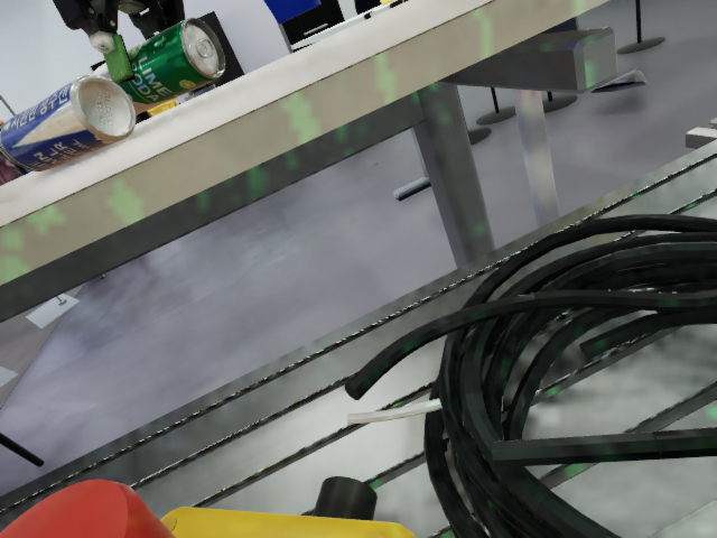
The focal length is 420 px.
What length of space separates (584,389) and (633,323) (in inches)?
1.26

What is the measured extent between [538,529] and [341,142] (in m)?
0.354

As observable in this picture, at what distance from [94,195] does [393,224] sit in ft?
6.521

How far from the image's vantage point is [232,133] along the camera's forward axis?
157 millimetres

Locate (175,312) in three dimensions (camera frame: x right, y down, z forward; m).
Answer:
(-0.959, 0.226, 2.225)

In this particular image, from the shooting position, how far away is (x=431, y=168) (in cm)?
46.3

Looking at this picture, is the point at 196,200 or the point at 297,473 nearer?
the point at 297,473

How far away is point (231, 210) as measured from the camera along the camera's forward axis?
15.86 inches

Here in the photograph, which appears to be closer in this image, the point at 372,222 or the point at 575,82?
the point at 575,82

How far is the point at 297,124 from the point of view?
16.1 centimetres

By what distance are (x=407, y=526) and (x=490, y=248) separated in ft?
1.247

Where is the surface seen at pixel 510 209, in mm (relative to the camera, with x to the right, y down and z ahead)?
(649, -256, 1818)

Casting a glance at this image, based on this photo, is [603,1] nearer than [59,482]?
Yes

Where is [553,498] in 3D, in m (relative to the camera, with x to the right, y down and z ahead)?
(0.044, 0.052, 0.096)

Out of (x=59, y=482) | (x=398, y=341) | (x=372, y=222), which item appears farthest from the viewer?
(x=372, y=222)

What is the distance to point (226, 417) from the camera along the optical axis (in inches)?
9.00

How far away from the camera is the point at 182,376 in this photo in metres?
1.701

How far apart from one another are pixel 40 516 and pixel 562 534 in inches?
3.89

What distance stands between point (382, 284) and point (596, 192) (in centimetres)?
91.9

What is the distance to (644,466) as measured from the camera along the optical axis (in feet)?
0.444

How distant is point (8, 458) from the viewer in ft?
5.497

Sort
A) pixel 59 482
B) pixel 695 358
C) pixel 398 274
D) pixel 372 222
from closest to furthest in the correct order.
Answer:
1. pixel 695 358
2. pixel 59 482
3. pixel 398 274
4. pixel 372 222

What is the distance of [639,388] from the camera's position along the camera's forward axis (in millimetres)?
157
